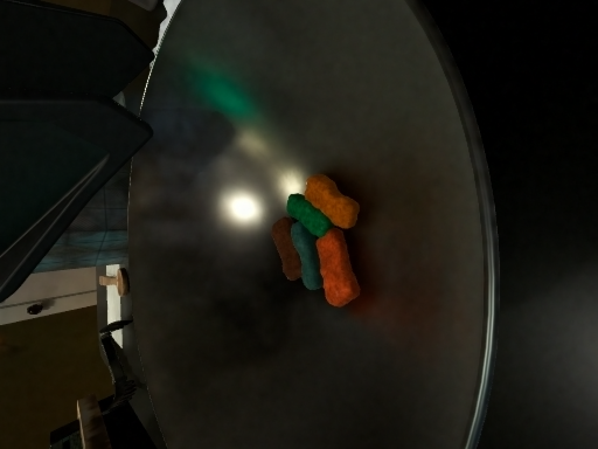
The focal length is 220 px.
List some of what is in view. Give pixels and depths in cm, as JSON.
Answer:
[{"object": "orange gummy sweet", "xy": [342, 209], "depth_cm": 7.9}, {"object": "green gummy sweet", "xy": [311, 218], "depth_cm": 9.2}, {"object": "brown gummy sweet", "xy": [290, 268], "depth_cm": 9.9}]

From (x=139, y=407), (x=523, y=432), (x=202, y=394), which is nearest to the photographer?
(x=523, y=432)

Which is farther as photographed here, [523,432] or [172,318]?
[172,318]

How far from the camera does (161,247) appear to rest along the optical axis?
10.4cm

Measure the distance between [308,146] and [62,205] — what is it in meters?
0.08

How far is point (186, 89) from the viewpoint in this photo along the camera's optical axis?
79 millimetres

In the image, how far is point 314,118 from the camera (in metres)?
0.08

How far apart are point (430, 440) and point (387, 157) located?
5.6 centimetres

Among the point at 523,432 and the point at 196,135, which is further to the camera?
the point at 196,135

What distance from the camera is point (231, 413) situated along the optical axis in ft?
0.23

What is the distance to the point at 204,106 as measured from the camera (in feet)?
0.28

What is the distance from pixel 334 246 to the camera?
0.08m

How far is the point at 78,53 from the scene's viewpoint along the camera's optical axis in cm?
7.0

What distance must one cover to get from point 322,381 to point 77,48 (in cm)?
13.2

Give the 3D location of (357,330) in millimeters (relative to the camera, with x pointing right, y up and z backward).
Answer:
(19, -34, -70)

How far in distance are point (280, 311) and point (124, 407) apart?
0.62 metres

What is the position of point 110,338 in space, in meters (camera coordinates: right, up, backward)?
(-0.424, -0.256, -0.484)

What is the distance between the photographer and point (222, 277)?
0.11m
